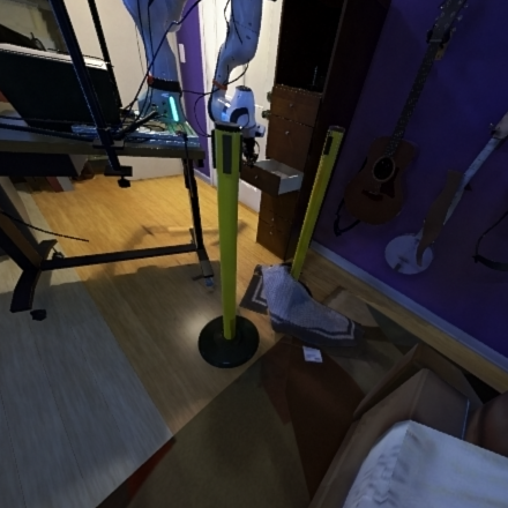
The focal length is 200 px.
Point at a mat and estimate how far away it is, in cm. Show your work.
Pixel: (276, 281)
Opposite edges: (253, 275), (350, 347)
Size in pixels = √((350 - 253)² + (347 - 275)²) = 121 px
Real size ≈ 85.5 cm
Depth = focal length · real size / size in pixels = 200 · 85.5 / 121 = 141.3 cm
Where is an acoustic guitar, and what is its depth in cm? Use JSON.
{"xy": [374, 196], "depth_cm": 129.7}
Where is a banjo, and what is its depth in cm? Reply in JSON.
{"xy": [412, 254], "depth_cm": 134.8}
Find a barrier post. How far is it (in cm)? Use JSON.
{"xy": [238, 337], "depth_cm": 116.0}
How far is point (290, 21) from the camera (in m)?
1.043
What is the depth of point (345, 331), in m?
1.303
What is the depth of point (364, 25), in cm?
96.4
